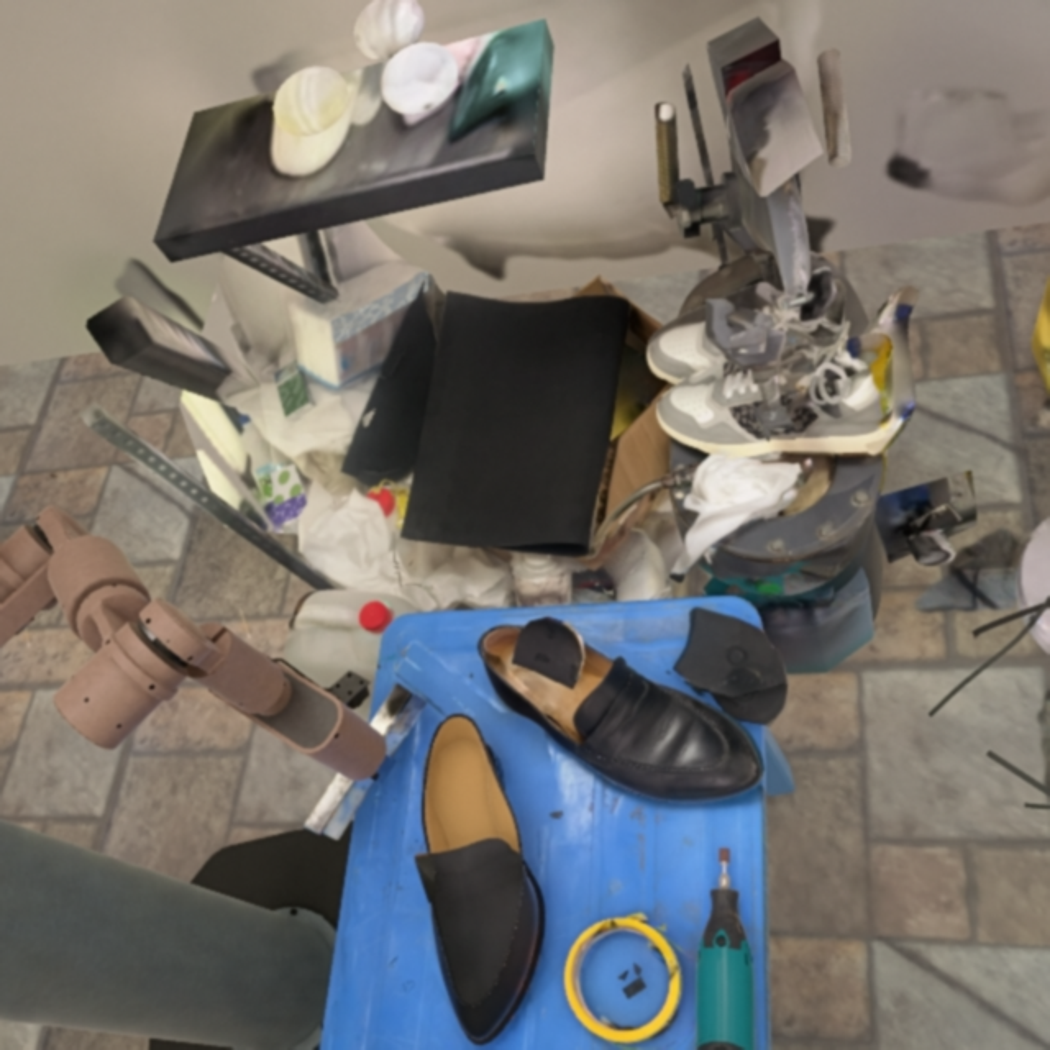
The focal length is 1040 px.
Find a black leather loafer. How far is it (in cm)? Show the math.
Location: (686, 765)
Edges: (477, 643), (746, 790)
Size in pixels = sqrt((746 - 477)**2 + (790 - 643)**2) = 307 px
True size ~ 29.4 cm
Distance from the camera = focal length * true size / size in pixels = 1040 * 29.4 / 307 = 99.6 cm
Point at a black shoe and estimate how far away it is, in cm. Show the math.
Location: (509, 911)
Edges: (442, 722), (511, 1019)
Size in pixels = sqrt((511 - 442)**2 + (1019 - 722)**2) = 305 px
True size ~ 27.5 cm
Distance from the camera = focal length * true size / size in pixels = 1040 * 27.5 / 305 = 93.8 cm
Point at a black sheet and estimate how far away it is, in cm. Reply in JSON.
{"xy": [553, 410], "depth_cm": 143.5}
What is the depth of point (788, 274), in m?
1.022
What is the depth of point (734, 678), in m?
1.018
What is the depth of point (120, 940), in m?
1.084
